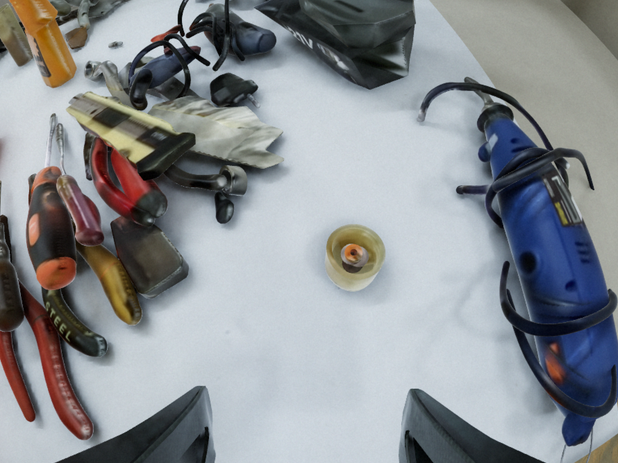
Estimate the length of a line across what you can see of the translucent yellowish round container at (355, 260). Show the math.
Actual size ≈ 3.5 cm
Edges: (355, 224), (355, 291)
Apparent size = 291 − 224 = 67 px
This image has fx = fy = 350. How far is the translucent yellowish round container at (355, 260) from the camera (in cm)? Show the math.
Distance from the camera = focal length × actual size ÷ apparent size = 350 × 3.5 ÷ 67 = 18.3 cm
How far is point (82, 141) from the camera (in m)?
0.228
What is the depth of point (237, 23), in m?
0.236
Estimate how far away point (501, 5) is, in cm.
34.3
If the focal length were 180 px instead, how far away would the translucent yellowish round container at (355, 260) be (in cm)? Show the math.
Distance from the camera = focal length × actual size ÷ apparent size = 180 × 3.5 ÷ 67 = 9.4 cm
